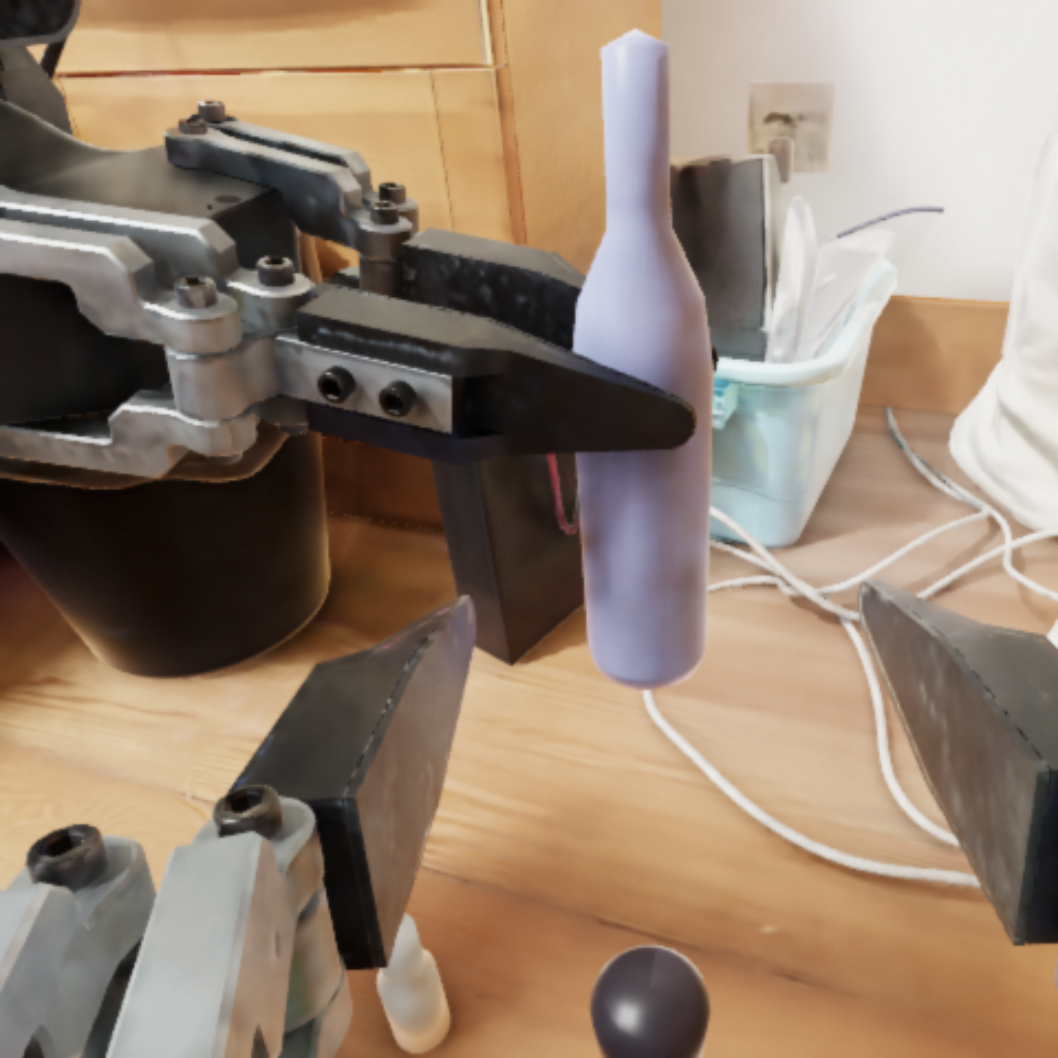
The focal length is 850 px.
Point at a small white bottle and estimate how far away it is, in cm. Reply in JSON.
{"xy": [413, 981], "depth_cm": 38.5}
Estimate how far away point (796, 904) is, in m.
0.464
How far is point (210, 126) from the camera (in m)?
0.174
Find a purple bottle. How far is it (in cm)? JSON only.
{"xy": [627, 547], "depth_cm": 14.7}
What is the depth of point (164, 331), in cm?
11.9
